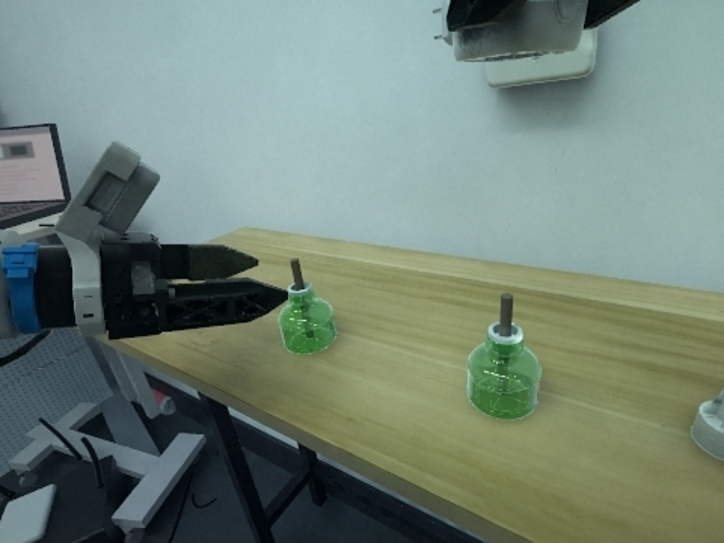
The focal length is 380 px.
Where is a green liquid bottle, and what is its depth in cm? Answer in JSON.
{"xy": [312, 326], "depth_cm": 29.7}
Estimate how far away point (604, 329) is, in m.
0.31
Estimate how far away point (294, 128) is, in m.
0.52
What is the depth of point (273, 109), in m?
0.52
